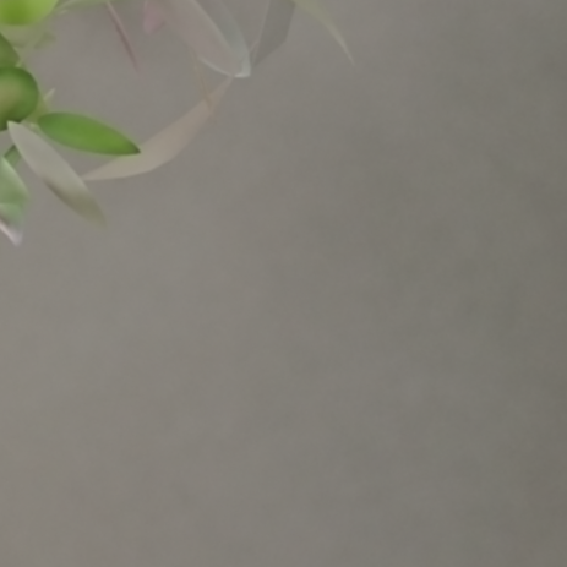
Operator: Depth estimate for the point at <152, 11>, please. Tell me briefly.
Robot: About 311 millimeters.
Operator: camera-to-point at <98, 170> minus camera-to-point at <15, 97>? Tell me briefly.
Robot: Around 55 millimeters, I think.
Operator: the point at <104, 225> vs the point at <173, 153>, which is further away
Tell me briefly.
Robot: Farther: the point at <173, 153>
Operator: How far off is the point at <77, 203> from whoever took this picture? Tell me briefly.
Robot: Close to 243 millimeters.
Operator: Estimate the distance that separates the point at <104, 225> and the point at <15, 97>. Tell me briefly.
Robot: approx 33 millimeters
